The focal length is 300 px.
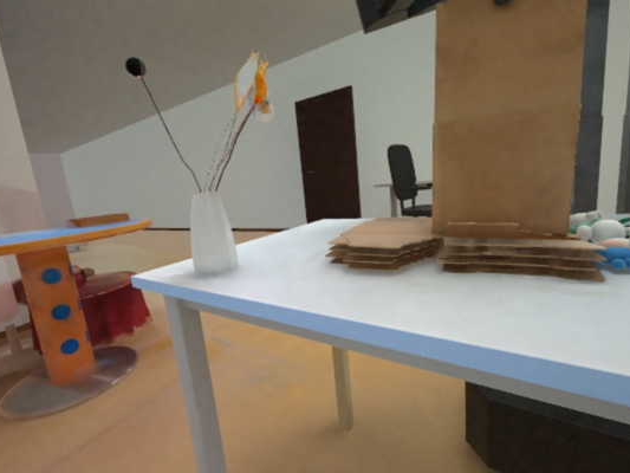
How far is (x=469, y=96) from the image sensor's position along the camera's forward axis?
393 mm

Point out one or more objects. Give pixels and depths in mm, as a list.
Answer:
- white vase (222, 256): 435 mm

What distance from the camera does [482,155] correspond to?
0.398m

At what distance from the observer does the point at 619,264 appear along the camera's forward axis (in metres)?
0.304

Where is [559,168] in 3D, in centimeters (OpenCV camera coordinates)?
(29.4, -8.2, 37.0)

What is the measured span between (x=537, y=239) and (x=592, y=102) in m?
0.653

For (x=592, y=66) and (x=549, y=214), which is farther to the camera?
(x=592, y=66)

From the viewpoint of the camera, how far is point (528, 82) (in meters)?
0.366

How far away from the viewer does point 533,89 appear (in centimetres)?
36.5

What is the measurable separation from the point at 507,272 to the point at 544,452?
717 mm

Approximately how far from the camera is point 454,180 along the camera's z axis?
418 millimetres

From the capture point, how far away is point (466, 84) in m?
0.393

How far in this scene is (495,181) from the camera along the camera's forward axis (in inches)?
15.70

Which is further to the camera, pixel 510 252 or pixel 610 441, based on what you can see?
pixel 610 441

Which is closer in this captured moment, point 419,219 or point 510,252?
point 510,252

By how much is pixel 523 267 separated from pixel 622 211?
2.320 ft

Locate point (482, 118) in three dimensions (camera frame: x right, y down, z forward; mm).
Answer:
(214, -151, 390)
